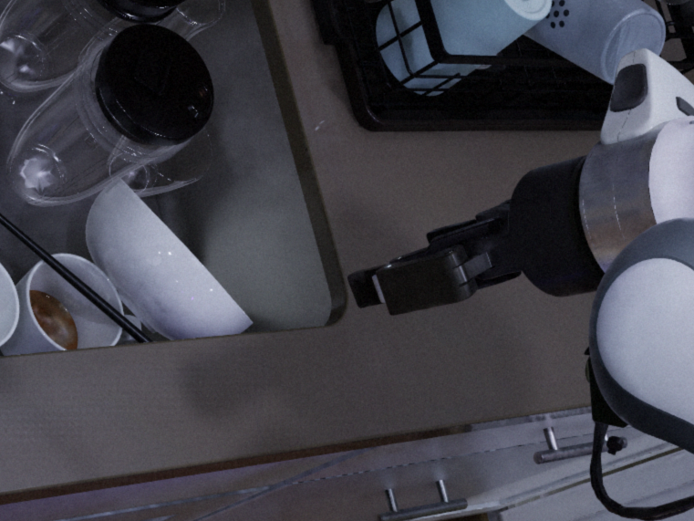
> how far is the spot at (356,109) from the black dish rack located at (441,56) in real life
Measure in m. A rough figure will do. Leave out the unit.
0.1
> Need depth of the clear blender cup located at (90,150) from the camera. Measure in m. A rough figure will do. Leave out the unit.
1.5
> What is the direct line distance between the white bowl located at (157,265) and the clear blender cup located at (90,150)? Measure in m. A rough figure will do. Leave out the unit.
0.1
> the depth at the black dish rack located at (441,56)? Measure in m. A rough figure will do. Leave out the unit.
1.6
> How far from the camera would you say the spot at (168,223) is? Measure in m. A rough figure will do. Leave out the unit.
1.7
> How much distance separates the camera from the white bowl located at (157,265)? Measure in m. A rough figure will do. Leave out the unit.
1.6
